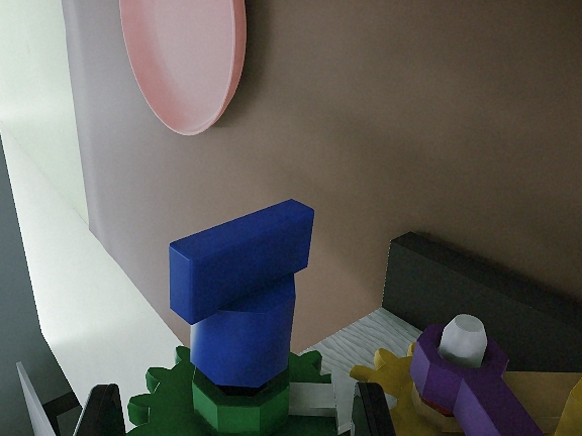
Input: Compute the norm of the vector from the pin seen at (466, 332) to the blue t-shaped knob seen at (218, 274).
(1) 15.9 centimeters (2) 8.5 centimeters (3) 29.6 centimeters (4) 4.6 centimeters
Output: (2)
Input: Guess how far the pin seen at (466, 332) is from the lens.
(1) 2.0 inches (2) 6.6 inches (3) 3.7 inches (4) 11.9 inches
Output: (2)
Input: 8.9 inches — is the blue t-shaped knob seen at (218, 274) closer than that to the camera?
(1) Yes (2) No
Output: (1)
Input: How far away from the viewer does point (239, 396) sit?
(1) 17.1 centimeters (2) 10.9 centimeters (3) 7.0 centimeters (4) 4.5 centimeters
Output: (1)
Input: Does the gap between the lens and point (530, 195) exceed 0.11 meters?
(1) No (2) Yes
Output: (2)
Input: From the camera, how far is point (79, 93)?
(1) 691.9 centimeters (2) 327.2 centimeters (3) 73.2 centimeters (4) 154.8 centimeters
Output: (3)
